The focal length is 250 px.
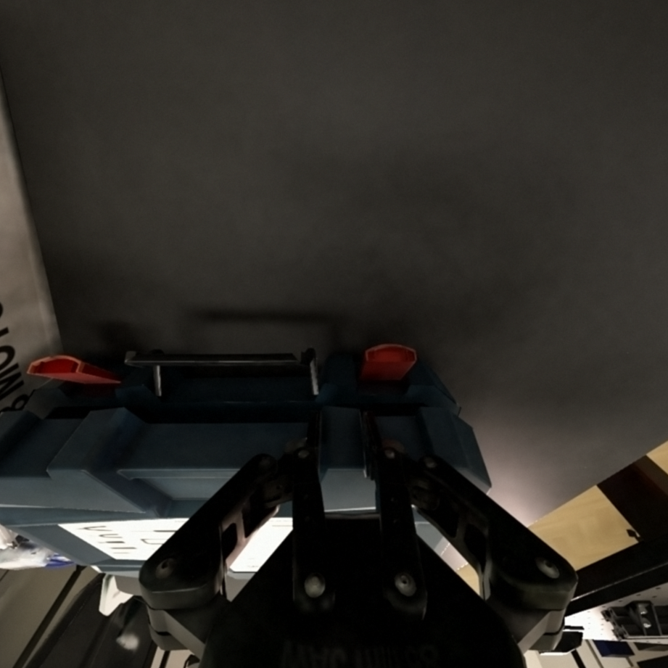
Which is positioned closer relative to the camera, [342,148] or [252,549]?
[342,148]

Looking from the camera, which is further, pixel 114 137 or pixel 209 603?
pixel 114 137

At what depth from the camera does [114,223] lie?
17.8cm

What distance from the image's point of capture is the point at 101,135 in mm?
151

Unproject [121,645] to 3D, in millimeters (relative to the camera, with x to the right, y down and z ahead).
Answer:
(-805, 1175, 987)

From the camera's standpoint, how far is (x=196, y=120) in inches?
5.84

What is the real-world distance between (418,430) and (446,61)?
22.6 centimetres

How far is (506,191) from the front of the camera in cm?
17.4

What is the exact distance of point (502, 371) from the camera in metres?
0.264

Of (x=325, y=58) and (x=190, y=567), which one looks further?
(x=325, y=58)

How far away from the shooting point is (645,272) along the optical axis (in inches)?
8.23

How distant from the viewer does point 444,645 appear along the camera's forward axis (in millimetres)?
67

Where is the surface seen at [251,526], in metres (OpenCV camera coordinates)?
(-0.037, 0.086, 0.116)

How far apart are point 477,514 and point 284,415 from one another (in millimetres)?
156

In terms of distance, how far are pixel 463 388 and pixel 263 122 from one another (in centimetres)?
28.9

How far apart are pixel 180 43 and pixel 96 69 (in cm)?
5.1

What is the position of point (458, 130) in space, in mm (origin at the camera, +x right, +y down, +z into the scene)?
(78, -127, 155)

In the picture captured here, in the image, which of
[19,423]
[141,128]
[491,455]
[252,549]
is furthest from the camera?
[491,455]

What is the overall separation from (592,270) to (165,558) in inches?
12.44

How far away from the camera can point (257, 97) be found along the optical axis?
0.144 metres

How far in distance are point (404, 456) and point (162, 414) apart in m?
0.202

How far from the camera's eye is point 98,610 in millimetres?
982

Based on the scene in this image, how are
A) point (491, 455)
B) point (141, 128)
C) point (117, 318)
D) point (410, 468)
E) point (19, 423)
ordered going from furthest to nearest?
point (491, 455)
point (117, 318)
point (19, 423)
point (141, 128)
point (410, 468)
